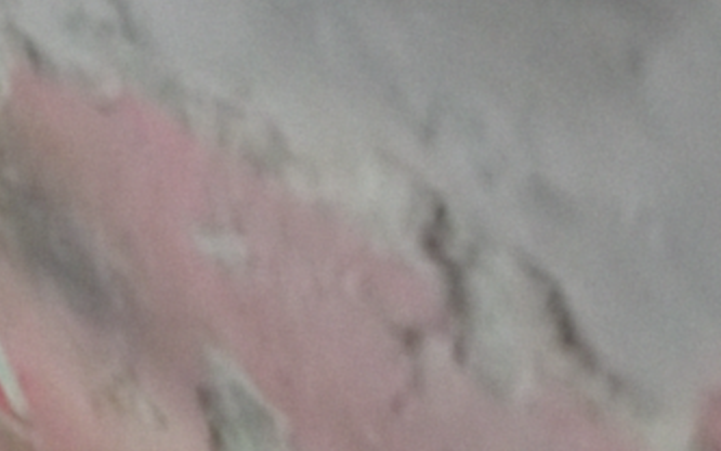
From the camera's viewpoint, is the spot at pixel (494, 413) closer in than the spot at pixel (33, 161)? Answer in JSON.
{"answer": true}
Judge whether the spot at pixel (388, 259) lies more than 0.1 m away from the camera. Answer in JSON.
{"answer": true}
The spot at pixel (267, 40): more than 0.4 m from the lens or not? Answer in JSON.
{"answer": false}
